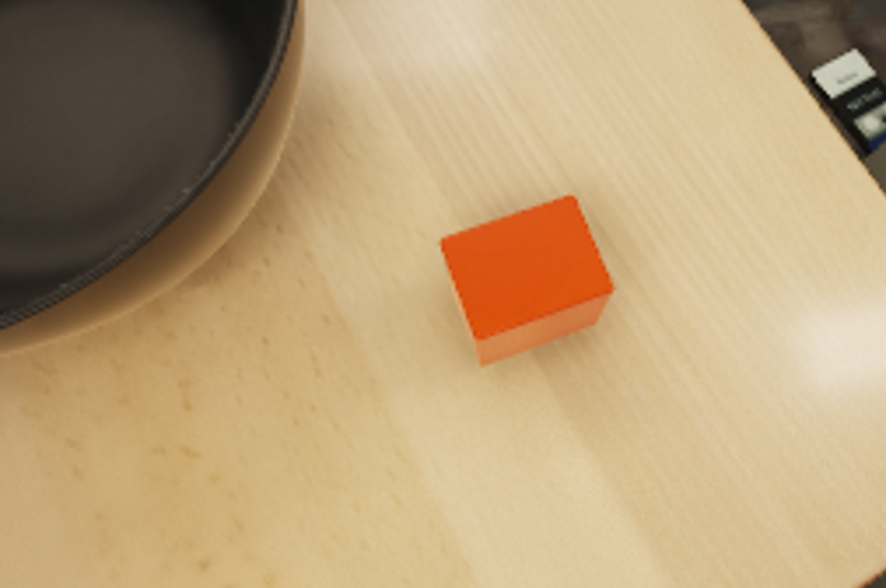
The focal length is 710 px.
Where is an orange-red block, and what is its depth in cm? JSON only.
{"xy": [527, 271], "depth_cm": 17.2}
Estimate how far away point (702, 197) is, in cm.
22.2
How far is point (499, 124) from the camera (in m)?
0.23
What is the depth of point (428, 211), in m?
0.21
